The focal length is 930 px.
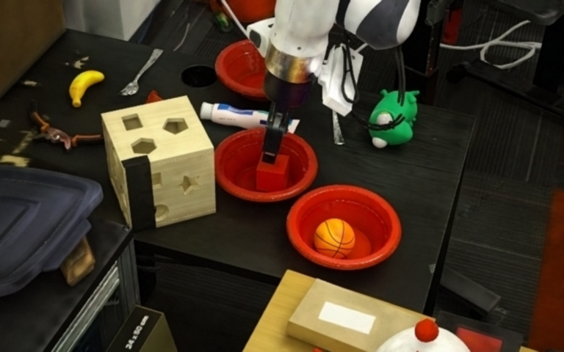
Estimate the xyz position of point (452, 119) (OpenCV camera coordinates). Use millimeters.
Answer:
(313, -103, 1707)

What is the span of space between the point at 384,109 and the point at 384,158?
0.084 m

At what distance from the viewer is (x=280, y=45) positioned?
1331 millimetres

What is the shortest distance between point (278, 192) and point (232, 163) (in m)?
0.130

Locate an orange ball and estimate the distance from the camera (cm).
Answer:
[342,236], 140.5 cm

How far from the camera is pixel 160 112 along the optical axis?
1.479 metres

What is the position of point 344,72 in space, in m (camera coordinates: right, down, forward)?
(0.094, -0.154, 1.388)

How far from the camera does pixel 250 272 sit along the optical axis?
1.428m

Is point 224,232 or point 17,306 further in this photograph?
point 224,232

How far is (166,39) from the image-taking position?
10.467 feet

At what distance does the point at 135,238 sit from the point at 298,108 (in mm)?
428

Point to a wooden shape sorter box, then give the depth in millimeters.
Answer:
(155,138), 1432 millimeters

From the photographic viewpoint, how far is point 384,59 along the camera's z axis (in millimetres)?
3110

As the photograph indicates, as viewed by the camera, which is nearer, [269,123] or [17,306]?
[17,306]

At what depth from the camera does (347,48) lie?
1405 millimetres

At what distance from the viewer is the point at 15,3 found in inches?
66.27

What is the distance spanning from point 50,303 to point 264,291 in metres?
1.145

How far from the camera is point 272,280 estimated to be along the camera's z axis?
1.424 m

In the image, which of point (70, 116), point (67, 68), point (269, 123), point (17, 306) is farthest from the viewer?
point (67, 68)
